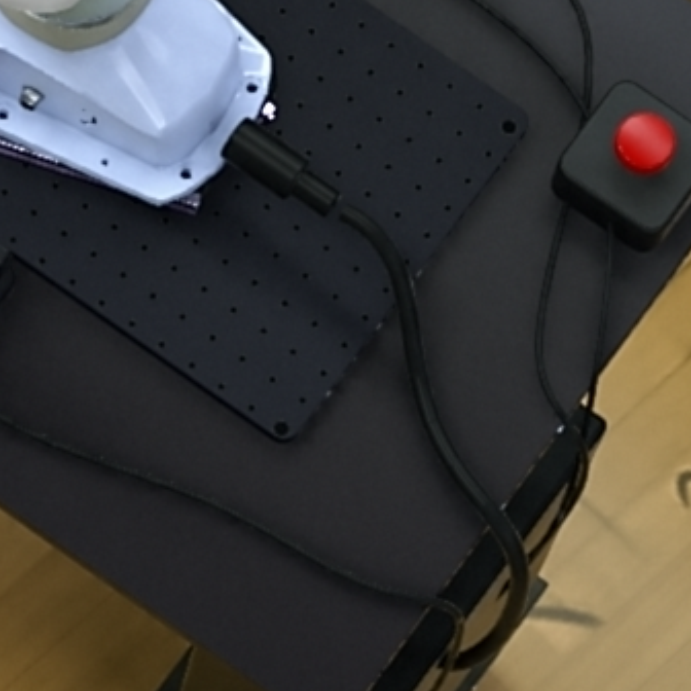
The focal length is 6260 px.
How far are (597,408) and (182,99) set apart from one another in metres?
0.976

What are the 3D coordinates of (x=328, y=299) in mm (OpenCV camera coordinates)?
(-12, -32, 4349)

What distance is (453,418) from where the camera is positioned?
14.252 feet

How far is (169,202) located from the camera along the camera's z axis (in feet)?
14.274

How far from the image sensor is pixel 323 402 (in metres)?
4.338

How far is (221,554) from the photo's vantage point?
4293 millimetres

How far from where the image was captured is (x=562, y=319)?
4376 millimetres

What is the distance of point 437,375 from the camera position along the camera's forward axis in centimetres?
435.3

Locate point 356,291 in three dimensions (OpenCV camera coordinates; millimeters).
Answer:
(8, -38, 4353)

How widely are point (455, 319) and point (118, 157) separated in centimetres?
26.4

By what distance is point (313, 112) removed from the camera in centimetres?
439.4

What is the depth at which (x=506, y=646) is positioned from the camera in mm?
5091

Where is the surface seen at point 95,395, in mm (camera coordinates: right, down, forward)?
(-172, 35, 4321)

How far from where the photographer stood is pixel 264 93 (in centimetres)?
434.1

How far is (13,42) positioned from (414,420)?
38.8cm

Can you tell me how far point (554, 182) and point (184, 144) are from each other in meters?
0.274
